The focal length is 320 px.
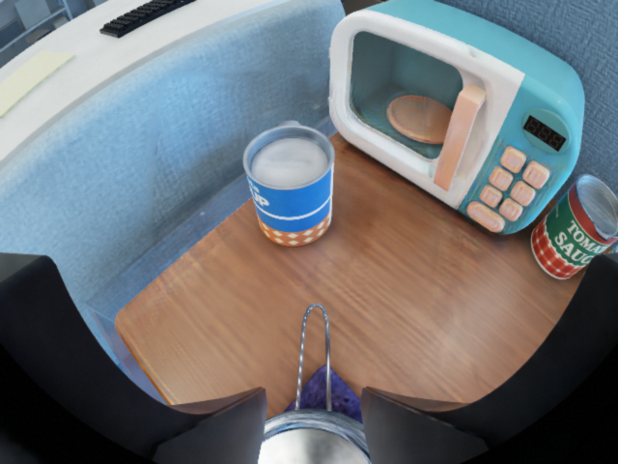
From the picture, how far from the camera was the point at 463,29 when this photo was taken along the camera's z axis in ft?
0.64

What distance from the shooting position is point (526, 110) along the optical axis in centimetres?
17.1

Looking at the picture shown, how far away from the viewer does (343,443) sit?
6.22 inches

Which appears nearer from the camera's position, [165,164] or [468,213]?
[468,213]

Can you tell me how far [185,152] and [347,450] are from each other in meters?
0.31

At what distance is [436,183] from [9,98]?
32.23 inches

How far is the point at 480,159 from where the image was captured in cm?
22.7

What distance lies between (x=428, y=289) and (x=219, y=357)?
0.574 ft

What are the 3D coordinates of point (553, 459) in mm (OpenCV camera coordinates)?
(17, 15, 13)

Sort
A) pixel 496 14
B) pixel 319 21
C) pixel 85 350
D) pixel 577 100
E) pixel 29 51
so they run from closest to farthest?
pixel 85 350, pixel 577 100, pixel 496 14, pixel 319 21, pixel 29 51

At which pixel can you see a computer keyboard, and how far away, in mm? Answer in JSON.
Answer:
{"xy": [146, 15], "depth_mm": 530}

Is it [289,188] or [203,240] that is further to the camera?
[203,240]

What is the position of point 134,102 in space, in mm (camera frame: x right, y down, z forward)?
(-160, -118, 249)

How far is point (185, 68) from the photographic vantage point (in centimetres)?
26.8

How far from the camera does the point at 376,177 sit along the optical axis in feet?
1.03

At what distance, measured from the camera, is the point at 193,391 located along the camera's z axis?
0.21m

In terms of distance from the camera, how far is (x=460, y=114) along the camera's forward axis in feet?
0.65

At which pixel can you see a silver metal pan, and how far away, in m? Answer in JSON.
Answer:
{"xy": [296, 410], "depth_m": 0.170}

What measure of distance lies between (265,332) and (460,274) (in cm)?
17.1
